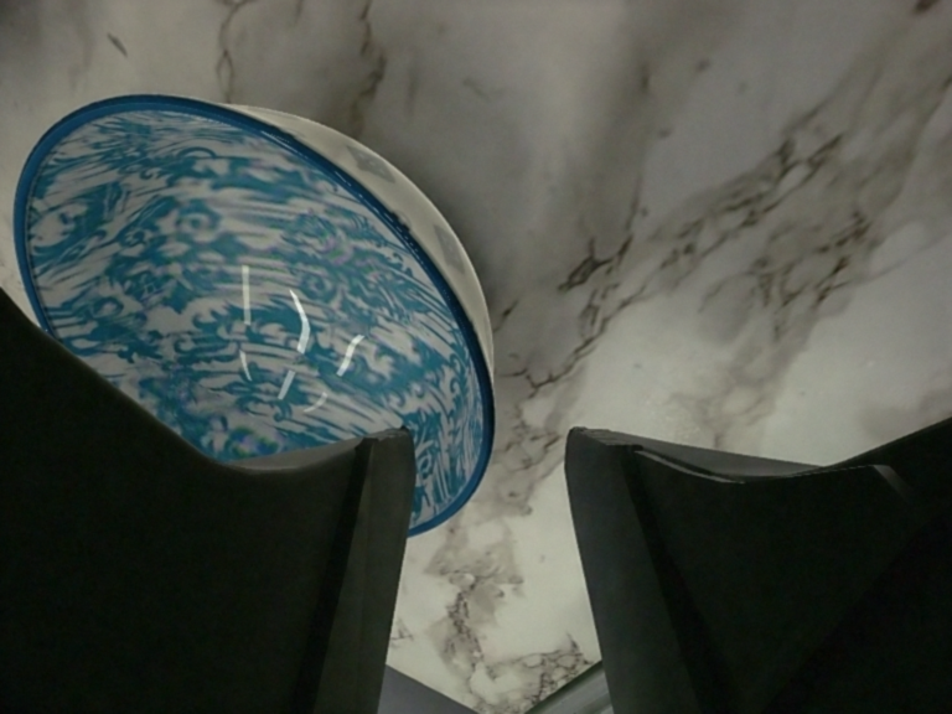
How far sideways must you move the gripper to be aligned with the surface at (903, 73)? (in cm) -> right: 7.9
How far is the surface at (684, 415) from where the fingertips are? (in cm) Leave out the unit. -> 8.3
Is the gripper's aim off the surface at (533, 26) by no more than 3 centimetres? -> no
Can you tell how far the surface at (533, 26) is from the camera? (in cm) Leave out the unit. -> 12.8
Determine the axial distance between the fingertips and the surface at (903, 73). (in cm) Leave out the unit. -> 3.9
